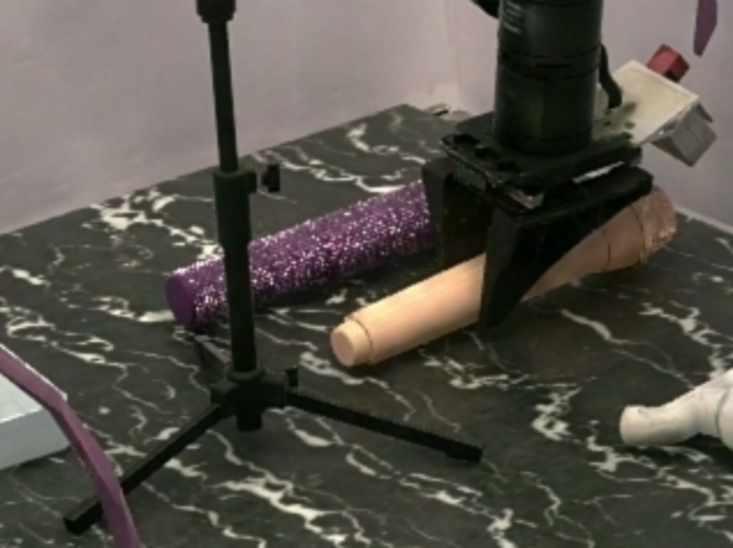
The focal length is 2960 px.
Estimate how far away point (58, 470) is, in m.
1.548
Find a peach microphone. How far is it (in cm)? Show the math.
Position in the image: (454, 306)
Opposite edges: (335, 351), (480, 287)
Span in pixels = √((480 − 335)² + (351 − 287)²) = 158 px
True span ≈ 9.2 cm
Distance from the camera = focal length × true span ÷ span in pixels = 2960 × 9.2 ÷ 158 = 172.4 cm
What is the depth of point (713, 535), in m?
1.440
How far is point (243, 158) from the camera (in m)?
1.953
